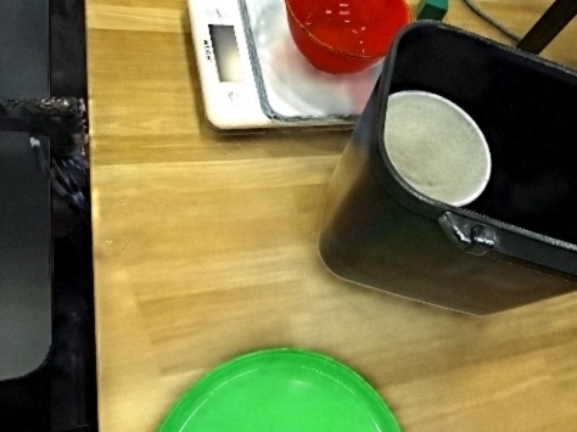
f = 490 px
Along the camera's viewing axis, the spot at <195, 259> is 0.372 m out.
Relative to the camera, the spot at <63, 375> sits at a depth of 0.894 m.
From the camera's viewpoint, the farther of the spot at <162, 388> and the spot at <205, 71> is the spot at <205, 71>.
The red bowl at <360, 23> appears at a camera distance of 0.458 m.
